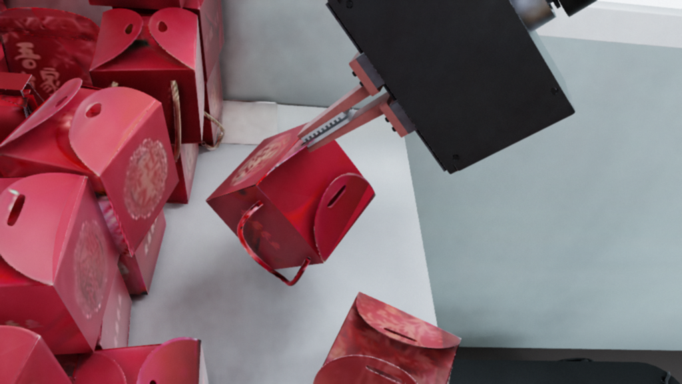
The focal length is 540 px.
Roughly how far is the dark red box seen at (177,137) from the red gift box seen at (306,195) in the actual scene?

Just about 15.8 centimetres.

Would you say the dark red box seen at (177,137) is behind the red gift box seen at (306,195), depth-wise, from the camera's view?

yes

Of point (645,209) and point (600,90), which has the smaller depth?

Going with point (600,90).

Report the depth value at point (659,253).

That's 106.3 centimetres.

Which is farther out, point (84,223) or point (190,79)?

Farther: point (190,79)

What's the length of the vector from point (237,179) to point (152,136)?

Straight line: 7.7 centimetres.

